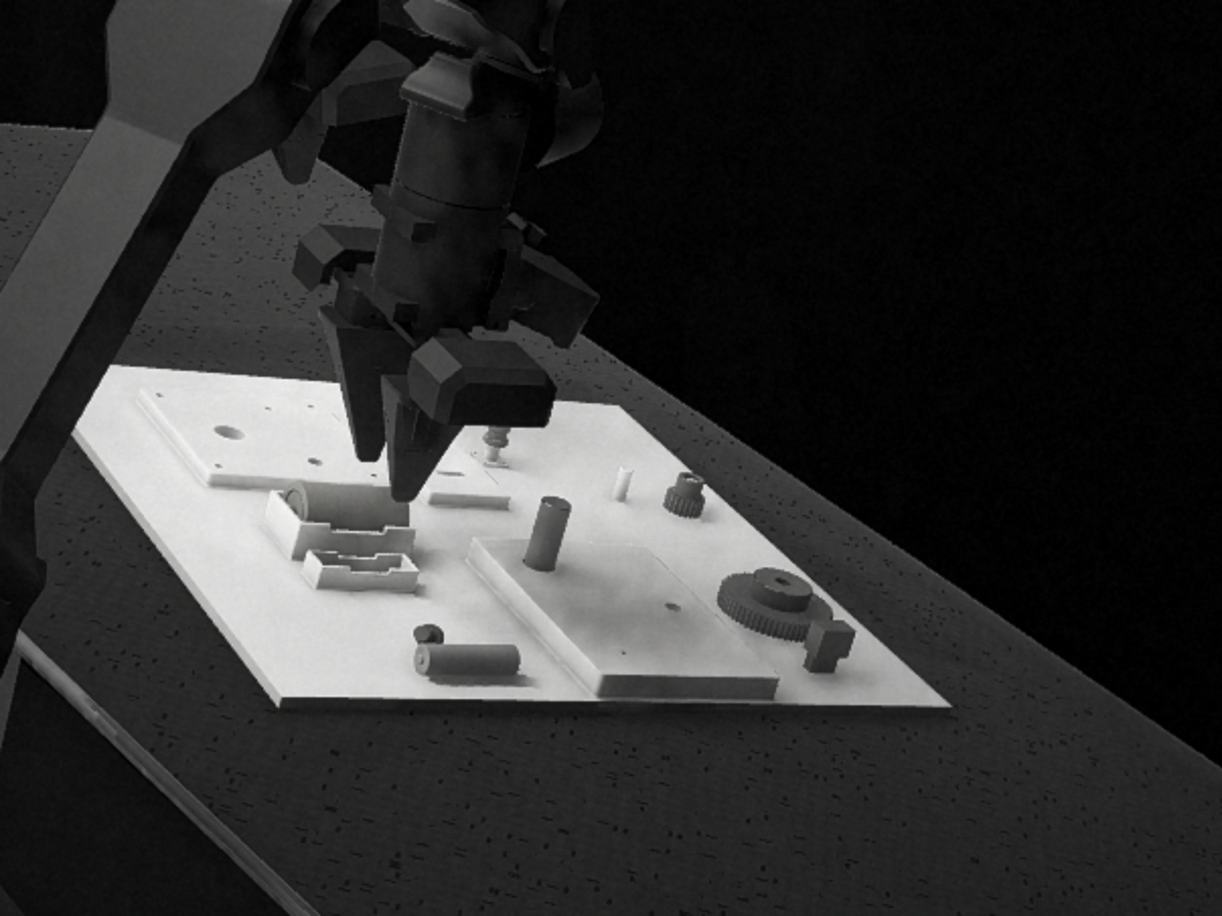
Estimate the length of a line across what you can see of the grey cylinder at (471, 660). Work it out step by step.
True span: about 5.3 cm
Edge pixels: (413, 660), (520, 660)
Span in pixels = 520 - 413 = 107 px
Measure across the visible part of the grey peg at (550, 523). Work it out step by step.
True span: about 4.0 cm
Edge pixels: (537, 571), (558, 496)
Span in pixels = sqrt((558 - 537)^2 + (571 - 496)^2) = 78 px
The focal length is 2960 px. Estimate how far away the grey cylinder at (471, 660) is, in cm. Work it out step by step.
Distance = focal length * true span / span in pixels = 2960 * 5.3 / 107 = 146.6 cm
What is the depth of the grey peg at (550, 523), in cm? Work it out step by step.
Distance = focal length * true span / span in pixels = 2960 * 4.0 / 78 = 151.8 cm
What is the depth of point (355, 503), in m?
1.491
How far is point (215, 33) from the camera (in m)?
1.116
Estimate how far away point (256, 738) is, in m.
1.308
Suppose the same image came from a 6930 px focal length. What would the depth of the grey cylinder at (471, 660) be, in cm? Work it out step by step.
Distance = focal length * true span / span in pixels = 6930 * 5.3 / 107 = 343.3 cm
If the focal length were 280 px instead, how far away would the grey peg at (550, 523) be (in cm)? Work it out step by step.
Distance = focal length * true span / span in pixels = 280 * 4.0 / 78 = 14.4 cm
